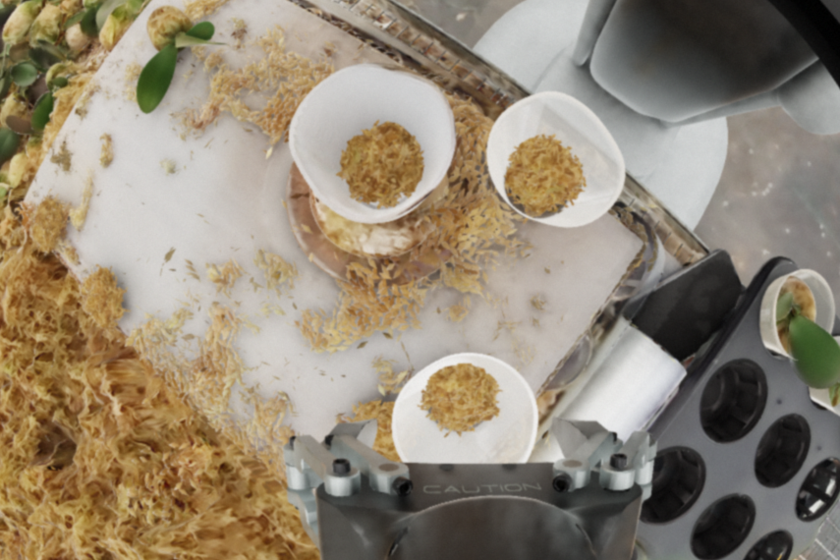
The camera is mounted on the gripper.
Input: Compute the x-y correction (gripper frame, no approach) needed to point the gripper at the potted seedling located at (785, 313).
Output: Right by 268 millimeters / up by 48 millimeters
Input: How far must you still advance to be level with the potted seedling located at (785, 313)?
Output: 64 millimeters
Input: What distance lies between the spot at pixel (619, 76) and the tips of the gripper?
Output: 411 millimeters
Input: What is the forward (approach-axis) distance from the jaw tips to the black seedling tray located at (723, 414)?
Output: 131 millimeters
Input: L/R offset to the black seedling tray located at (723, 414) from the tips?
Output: Right by 254 millimeters
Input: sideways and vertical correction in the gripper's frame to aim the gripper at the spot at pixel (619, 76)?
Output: Right by 184 millimeters / up by 306 millimeters
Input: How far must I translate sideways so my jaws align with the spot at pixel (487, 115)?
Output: Right by 26 millimeters
